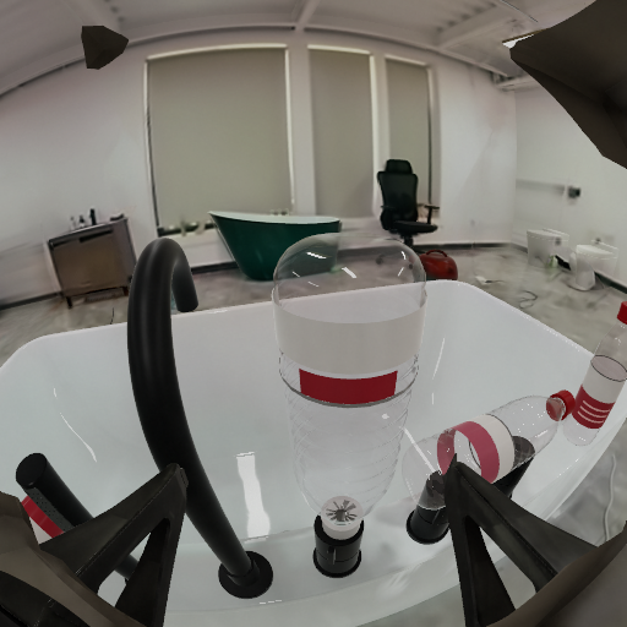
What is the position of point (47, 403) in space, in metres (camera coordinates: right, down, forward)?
(-0.812, 0.274, 0.667)

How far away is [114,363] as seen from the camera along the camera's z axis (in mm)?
784

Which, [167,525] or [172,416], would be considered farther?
[172,416]

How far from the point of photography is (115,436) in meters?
0.805

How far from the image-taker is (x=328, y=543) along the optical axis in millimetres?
195

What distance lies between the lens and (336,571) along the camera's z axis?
0.221 meters

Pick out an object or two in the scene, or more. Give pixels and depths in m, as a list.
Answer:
- black curved tub spout [163, 393]: 0.126 m
- black knob handle [330, 548]: 0.193 m
- empty bottle [376, 311]: 0.098 m

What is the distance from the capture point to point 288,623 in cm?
29.2

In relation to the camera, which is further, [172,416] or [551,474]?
[551,474]

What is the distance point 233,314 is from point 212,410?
12.53 inches

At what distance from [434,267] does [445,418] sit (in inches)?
41.51

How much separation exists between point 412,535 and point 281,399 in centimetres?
71.6

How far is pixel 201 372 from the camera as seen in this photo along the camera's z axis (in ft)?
2.821

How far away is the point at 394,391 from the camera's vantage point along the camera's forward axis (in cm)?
11.4

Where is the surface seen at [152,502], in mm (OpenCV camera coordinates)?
(-45, 53, 67)

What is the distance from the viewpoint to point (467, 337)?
3.031ft

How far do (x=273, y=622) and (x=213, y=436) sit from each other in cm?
69.0

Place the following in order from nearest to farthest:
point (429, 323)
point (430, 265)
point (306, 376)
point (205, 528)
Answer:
point (306, 376) → point (205, 528) → point (429, 323) → point (430, 265)
